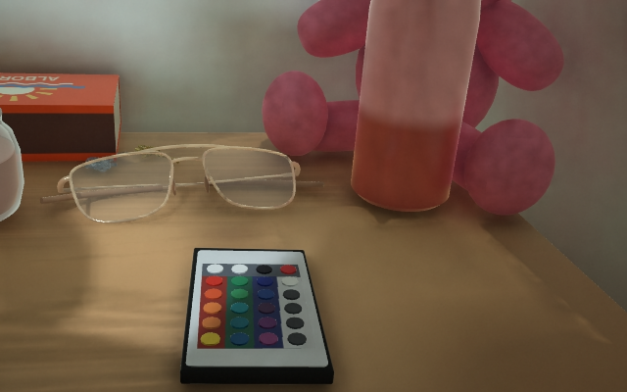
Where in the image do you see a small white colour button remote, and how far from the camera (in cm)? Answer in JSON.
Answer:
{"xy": [228, 312], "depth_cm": 27.1}

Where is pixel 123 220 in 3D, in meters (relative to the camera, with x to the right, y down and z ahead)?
(-0.102, 0.013, 0.349)

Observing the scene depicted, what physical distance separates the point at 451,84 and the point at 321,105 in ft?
0.335

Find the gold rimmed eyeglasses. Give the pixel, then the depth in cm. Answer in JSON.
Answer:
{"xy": [259, 174], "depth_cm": 39.2}

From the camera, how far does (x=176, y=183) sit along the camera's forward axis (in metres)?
0.394

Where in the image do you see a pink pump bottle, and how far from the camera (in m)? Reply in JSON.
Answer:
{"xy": [399, 56], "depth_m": 0.351}

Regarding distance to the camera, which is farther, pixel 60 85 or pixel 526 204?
pixel 60 85

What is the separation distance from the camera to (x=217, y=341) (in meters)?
0.251

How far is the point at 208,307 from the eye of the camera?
27.1cm

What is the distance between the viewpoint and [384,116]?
0.367 m

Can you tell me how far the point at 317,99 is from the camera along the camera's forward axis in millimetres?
430

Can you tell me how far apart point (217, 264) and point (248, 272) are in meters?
0.016

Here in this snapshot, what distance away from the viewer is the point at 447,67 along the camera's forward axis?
0.352 metres

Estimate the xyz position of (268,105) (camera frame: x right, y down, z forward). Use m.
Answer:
(-0.030, -0.061, 0.438)

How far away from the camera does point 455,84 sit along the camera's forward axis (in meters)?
0.359

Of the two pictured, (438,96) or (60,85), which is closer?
(438,96)

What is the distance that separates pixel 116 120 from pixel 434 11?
227mm

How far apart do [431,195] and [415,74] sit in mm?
74

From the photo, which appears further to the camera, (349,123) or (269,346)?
(349,123)

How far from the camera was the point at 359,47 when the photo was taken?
0.463 m
